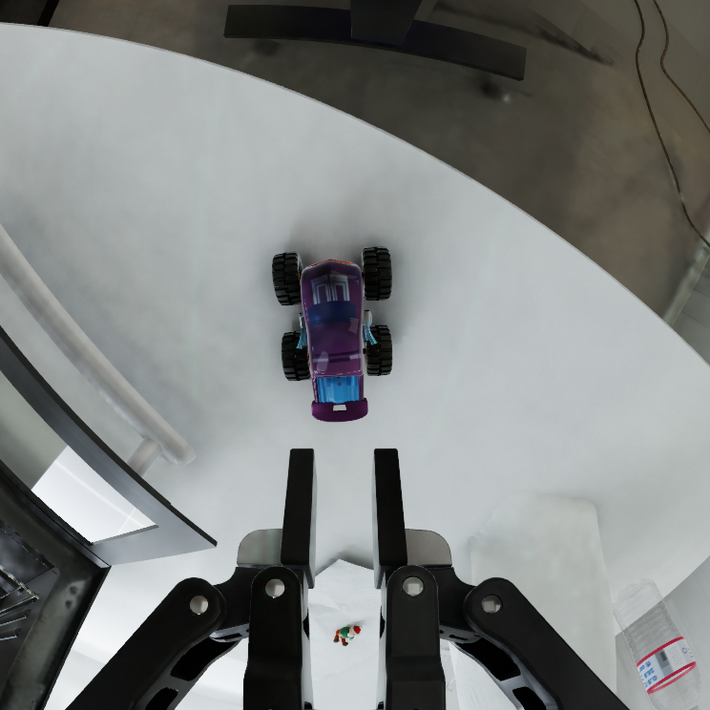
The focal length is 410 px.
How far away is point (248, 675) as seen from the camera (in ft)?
0.205

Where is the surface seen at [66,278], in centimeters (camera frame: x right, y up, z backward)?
(-16.6, 4.5, -19.3)

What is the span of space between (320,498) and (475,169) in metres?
0.843

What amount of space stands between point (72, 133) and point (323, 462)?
0.804ft

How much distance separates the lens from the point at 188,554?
29.5cm

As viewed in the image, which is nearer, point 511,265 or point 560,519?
point 511,265

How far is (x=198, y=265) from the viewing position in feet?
0.643

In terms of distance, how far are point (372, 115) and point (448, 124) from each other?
0.173 meters

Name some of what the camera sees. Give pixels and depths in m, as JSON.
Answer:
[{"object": "water bottle", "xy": [672, 662], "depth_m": 0.248}, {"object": "black toaster oven", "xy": [112, 504], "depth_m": 0.204}, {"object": "purple toy car", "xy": [328, 366], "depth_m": 0.167}]

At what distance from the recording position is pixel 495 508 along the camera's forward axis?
278 mm

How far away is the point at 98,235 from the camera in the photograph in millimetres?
185

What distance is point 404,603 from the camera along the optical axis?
3.13 inches

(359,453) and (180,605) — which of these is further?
(359,453)

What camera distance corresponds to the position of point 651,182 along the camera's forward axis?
85.0cm

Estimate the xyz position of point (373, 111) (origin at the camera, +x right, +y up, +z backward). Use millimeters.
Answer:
(44, 536, -793)

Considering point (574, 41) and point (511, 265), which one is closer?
point (511, 265)

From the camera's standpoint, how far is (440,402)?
23.6 centimetres

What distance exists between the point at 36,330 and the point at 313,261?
0.604 ft
